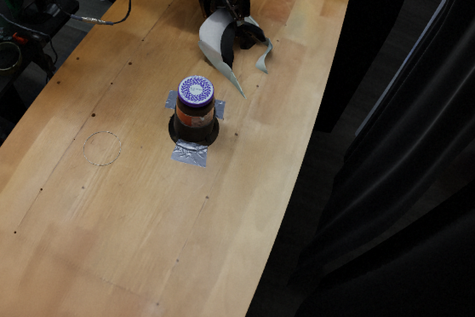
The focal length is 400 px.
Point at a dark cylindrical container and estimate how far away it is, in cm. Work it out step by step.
Pixel: (191, 118)
Opposite edges: (176, 111), (213, 111)
Size in the image = 213 - 176 = 37 px
Real size ~ 7.0 cm
Depth = focal length * real size / size in the image = 400 * 7.0 / 37 = 75.7 cm
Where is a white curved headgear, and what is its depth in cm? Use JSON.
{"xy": [212, 39], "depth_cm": 87.5}
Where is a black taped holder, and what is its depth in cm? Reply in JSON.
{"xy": [209, 131], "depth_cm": 78.9}
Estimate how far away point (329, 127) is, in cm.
179.5
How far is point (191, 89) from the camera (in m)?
0.711
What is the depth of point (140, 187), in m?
0.746
